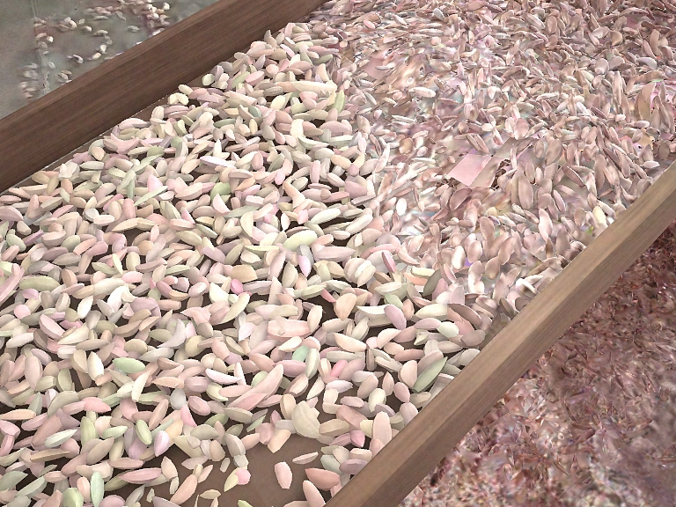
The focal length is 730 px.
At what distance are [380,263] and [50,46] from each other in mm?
1240

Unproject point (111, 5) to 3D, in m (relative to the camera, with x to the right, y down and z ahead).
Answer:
(-0.505, -0.552, 1.616)

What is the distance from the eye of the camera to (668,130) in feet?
2.218

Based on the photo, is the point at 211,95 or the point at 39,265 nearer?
the point at 39,265

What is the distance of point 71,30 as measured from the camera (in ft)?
5.205

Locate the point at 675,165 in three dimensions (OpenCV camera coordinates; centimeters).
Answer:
(26.0, -6.8, 55.9)

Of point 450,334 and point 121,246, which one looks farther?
point 121,246

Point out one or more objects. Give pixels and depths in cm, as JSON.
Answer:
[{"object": "brown wooden tray", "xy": [515, 339], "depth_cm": 47.5}]

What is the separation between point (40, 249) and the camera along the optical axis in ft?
2.131

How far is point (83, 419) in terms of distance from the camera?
21.13 inches

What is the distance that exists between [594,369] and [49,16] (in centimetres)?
138.8

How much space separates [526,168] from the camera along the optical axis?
644 mm

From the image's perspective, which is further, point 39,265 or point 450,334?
point 39,265

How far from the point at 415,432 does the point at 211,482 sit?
150 mm

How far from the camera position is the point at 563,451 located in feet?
2.635

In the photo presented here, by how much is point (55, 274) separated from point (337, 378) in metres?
0.274

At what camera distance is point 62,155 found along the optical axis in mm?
743

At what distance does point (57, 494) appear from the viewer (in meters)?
0.493
